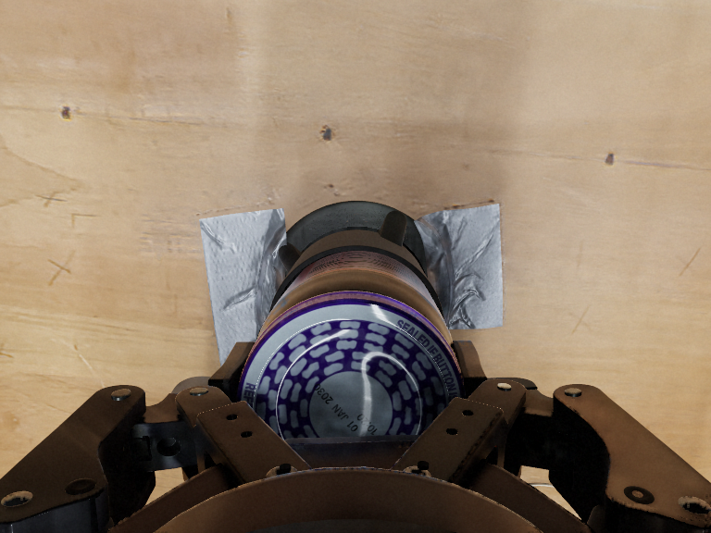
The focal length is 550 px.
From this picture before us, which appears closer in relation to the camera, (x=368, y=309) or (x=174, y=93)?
(x=368, y=309)

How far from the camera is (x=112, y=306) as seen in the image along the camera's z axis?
0.31 meters

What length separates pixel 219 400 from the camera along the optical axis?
0.15 meters

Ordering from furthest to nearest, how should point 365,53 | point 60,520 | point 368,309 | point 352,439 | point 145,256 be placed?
1. point 145,256
2. point 365,53
3. point 368,309
4. point 352,439
5. point 60,520

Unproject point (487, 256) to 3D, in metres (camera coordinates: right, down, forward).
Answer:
(0.074, -0.005, 0.309)

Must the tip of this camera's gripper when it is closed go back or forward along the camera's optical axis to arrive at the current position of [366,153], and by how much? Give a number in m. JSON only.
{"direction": "forward", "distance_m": 0.092}

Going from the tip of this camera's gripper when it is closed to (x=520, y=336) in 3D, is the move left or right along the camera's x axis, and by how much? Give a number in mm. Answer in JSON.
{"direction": "right", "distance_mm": 96}

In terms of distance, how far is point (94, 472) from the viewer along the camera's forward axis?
0.360ft

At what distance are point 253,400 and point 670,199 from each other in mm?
261

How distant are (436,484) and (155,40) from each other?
285 mm

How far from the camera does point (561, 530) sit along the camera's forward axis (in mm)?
96

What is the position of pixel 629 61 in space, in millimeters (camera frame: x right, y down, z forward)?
(143, -107, 288)

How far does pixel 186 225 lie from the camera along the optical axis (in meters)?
0.30

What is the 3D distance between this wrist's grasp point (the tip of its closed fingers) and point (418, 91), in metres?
0.16

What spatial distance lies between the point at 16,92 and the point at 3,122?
0.02 meters

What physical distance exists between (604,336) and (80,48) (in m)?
0.33

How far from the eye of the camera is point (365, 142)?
29.6cm

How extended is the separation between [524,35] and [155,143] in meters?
0.20

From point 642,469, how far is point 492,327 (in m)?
0.21

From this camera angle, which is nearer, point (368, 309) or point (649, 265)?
point (368, 309)

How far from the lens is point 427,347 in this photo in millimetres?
152

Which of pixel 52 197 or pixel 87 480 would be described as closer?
pixel 87 480

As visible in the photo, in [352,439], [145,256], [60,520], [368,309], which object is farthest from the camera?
[145,256]

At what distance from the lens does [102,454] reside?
12.2 cm

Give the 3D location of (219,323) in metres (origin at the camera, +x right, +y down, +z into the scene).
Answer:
(-0.078, 0.033, 0.316)

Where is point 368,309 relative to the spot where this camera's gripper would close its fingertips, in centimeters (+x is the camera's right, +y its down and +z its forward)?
(0.4, -2.4, -5.4)

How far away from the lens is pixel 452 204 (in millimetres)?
303
